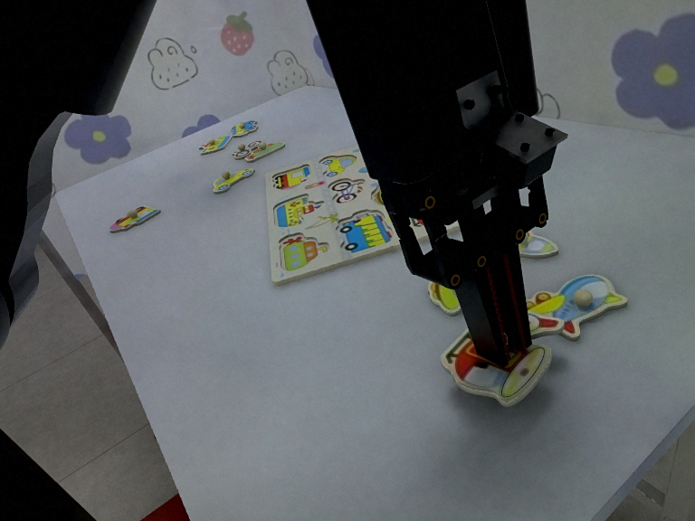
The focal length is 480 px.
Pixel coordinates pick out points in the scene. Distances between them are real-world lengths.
Q: distance between pixel 572,502 and pixel 394,147? Roughly is fine. Tell me briefly. -> From pixel 572,502 to pixel 394,147 it is 21 cm.
What's the camera depth reading for pixel 572,502? Roughly is fine. Tell me briefly. -> The z-distance from the camera to pixel 572,502 is 25 cm.
Now find how far pixel 542,443 is from pixel 116,176. Roughly is fine. Tell me briefly. -> Pixel 116,176 and pixel 542,443 are 90 cm apart.
Compute the depth of pixel 542,443 in camera coordinates. Roughly is fine. Tell me briefly. -> The camera's distance to pixel 542,443 comes out to 28 cm.
From where this photo was taken, how far away is pixel 394,147? Roughly is fine. Use a full sentence. -> Relative to the camera, pixel 394,147 sits at a depth of 21 cm.
Could you estimate how far pixel 505,194 is from the camera? Roughly is fine. Use a full sentence. -> From where the picture was taken, pixel 505,194 is about 25 cm away.
Please tell me whether pixel 572,270 or pixel 116,176 is farther from the camera. Use a full sentence. -> Between pixel 572,270 and pixel 116,176, the more distant from the lens is pixel 116,176.
